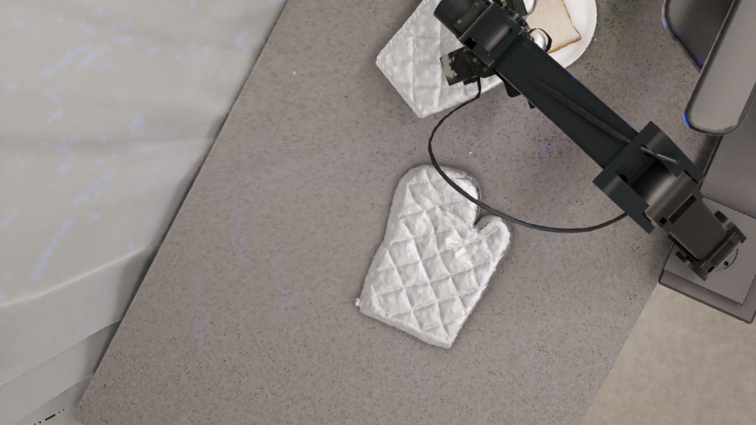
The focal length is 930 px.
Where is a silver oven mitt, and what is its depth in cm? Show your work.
Pixel: (430, 238)
Edge pixels: (385, 233), (490, 281)
Span in the image = √((490 − 385)² + (281 − 233)²) = 115 px
Actual span ≈ 18.4 cm
Distance = focal length × actual span ÷ span in the image = 930 × 18.4 ÷ 115 = 148.8 cm
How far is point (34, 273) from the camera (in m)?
1.230
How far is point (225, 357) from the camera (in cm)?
152.6
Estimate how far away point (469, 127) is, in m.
1.484
